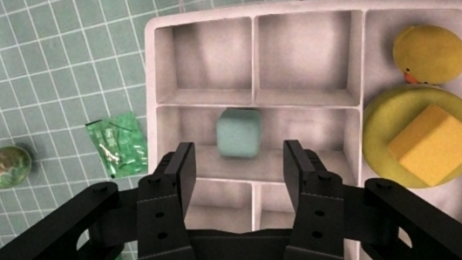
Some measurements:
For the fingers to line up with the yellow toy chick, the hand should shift 0.098 meters right.
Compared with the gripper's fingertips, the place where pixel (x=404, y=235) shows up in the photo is lower.
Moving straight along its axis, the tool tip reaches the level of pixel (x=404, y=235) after 0.038 meters.
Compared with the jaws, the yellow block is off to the right.
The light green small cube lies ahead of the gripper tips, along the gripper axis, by 0.040 meters.
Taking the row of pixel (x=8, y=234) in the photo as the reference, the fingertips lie above it.
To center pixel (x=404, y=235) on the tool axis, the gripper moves 0.110 meters right and 0.068 meters down.
